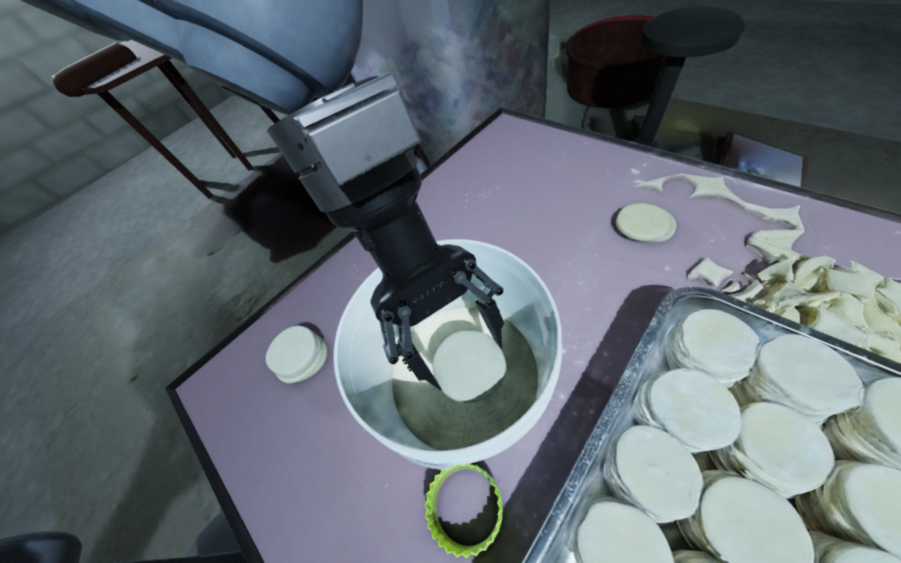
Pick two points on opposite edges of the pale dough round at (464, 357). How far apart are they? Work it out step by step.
Actual span ≈ 7.4 cm
Edges: (451, 334), (487, 398)
Apparent span = √((487 − 451)² + (398 − 334)²) = 73 px
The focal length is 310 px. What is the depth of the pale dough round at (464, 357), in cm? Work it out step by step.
Depth = focal length × actual span ÷ apparent span = 310 × 7.4 ÷ 73 = 31.4 cm
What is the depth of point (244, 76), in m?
0.153
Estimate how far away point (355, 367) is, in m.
0.302
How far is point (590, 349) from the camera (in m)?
0.414
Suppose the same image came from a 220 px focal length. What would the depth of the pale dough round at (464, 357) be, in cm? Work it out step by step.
Depth = focal length × actual span ÷ apparent span = 220 × 7.4 ÷ 73 = 22.3 cm
